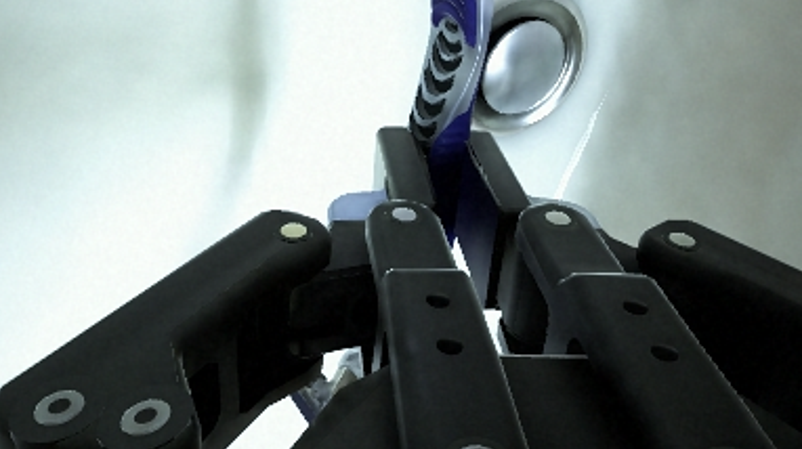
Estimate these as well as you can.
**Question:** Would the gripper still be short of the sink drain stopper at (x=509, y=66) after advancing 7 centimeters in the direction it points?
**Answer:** yes

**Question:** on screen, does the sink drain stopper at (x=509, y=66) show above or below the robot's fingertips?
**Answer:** above

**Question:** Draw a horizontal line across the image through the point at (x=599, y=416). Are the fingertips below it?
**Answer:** no

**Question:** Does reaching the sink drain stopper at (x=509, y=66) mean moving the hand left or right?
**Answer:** right

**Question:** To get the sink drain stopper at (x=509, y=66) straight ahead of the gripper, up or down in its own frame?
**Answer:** down

